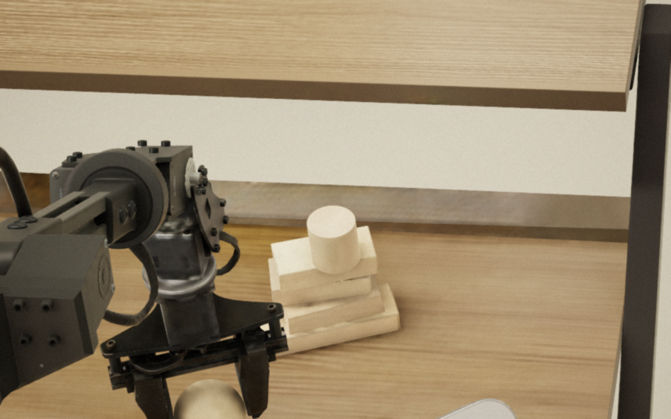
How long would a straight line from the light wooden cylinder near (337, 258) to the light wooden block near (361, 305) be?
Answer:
~0.05 m
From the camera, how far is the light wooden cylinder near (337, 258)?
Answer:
Looks like 1.39 m.
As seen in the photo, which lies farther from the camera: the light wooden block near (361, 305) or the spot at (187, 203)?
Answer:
The light wooden block near (361, 305), I'd say.
